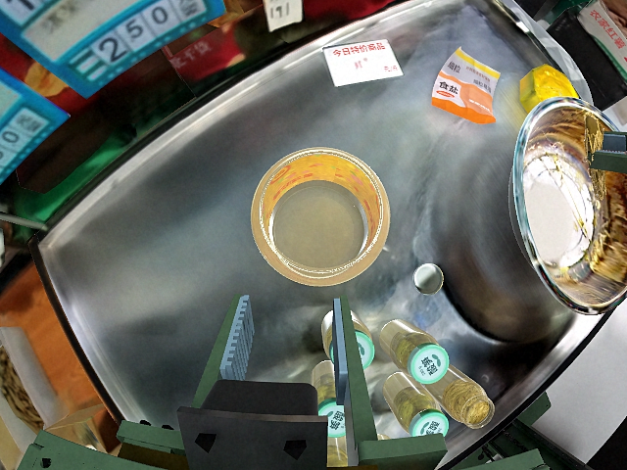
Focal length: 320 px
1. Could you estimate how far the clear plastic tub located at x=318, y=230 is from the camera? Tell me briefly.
518 mm or so.
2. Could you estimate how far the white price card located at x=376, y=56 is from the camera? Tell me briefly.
550 mm or so.
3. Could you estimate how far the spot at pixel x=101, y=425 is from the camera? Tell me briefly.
463 mm or so.
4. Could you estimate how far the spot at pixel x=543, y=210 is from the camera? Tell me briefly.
525 mm or so.
